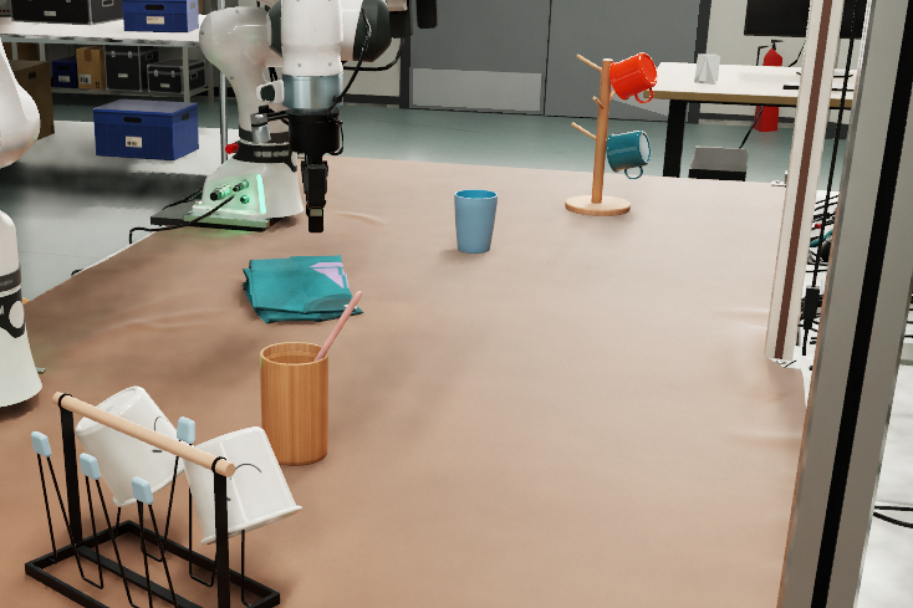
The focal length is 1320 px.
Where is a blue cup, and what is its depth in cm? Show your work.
Position in the image: (473, 225)
Edge pixels: (475, 188), (475, 253)
Apparent size = 253 − 188 = 65 px
Physical size ≈ 12.5 cm
Distance from the camera = focal length × physical size / apparent size = 1320 × 12.5 / 65 = 253.8 cm
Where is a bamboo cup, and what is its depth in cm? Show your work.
Position in the image: (290, 381)
Edge pixels: (294, 342), (294, 466)
Apparent size = 466 − 342 = 124 px
Physical size ≈ 14.9 cm
Distance from the camera = focal length × physical size / apparent size = 1320 × 14.9 / 124 = 158.6 cm
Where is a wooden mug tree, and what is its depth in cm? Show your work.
Position in the image: (612, 204)
Edge pixels: (596, 216), (608, 59)
Apparent size = √((608 − 596)² + (216 − 59)²) = 157 px
Physical size ≈ 30.7 cm
Distance from the camera = focal length × physical size / apparent size = 1320 × 30.7 / 157 = 258.1 cm
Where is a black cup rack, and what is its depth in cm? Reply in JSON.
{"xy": [149, 438], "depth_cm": 119.9}
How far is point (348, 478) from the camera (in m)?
1.524
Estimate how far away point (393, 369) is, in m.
1.856
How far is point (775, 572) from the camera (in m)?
1.317
